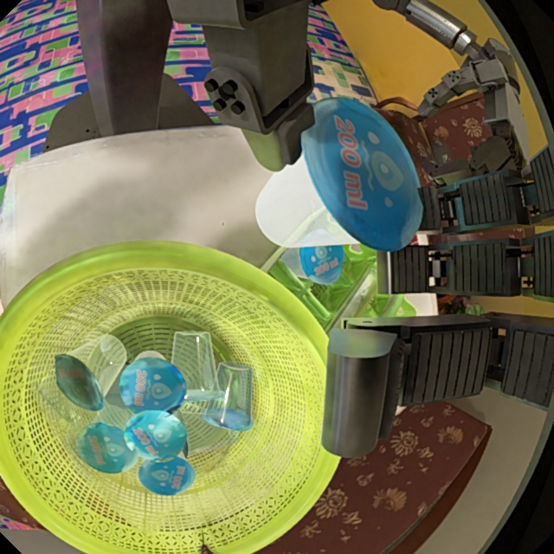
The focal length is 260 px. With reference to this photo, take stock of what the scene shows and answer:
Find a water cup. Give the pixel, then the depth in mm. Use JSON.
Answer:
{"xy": [109, 451], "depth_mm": 196}

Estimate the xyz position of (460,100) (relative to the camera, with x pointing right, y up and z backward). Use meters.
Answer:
(1.126, 1.083, -1.050)

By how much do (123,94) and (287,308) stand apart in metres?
0.527

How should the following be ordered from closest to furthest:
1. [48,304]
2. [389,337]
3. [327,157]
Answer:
[389,337] < [327,157] < [48,304]

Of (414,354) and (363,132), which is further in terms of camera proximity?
(363,132)

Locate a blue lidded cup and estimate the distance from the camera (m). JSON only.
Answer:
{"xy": [360, 157], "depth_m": 0.091}

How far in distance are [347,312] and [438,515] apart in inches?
36.45

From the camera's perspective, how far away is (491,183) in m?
0.081

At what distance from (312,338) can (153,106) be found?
0.636 meters

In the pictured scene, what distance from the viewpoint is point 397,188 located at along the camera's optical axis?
0.330 feet

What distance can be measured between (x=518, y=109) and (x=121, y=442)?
2.104ft

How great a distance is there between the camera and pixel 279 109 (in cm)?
7.2

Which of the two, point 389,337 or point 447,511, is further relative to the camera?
point 447,511

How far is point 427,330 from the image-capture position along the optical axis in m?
0.063

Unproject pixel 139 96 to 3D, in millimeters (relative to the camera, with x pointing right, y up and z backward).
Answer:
(-298, 392, -412)

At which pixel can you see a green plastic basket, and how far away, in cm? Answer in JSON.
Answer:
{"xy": [30, 303], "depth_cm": 11.6}

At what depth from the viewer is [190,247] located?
0.572ft

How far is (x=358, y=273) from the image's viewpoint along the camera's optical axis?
41.2cm

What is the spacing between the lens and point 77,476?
0.165 metres

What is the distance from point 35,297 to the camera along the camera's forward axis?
0.119 m
